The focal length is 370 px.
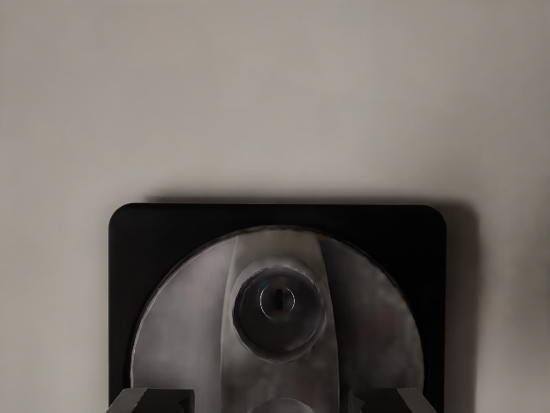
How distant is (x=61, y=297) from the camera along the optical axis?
0.096 m

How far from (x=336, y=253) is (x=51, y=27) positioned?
0.094 meters

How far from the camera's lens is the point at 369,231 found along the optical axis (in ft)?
0.306

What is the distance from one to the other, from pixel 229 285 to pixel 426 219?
2.05 inches

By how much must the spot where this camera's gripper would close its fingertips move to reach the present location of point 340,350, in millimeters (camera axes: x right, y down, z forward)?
(18, -9, 15)

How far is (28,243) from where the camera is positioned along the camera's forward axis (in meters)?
0.096

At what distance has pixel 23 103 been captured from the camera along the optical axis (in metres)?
0.095

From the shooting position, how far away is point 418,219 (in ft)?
0.308

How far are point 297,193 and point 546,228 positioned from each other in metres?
0.068

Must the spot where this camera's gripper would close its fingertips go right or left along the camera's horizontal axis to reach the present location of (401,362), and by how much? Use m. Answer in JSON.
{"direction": "right", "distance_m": 0.034}

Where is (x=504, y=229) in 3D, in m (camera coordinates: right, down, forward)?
(0.062, 0.006, 0.099)

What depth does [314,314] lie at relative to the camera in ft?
0.269

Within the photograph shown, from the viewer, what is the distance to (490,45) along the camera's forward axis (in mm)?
98

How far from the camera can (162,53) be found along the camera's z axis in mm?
96

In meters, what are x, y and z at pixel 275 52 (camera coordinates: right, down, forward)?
(0.000, -0.041, 0.097)

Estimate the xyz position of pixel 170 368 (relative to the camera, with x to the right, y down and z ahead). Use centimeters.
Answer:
(-2.7, 4.2, 9.5)

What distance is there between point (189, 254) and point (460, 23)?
9.4 cm

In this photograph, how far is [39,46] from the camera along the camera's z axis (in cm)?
9.5

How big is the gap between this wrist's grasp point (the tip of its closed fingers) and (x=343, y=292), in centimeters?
3.4

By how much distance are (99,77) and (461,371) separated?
124mm

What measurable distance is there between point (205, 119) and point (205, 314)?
51 millimetres
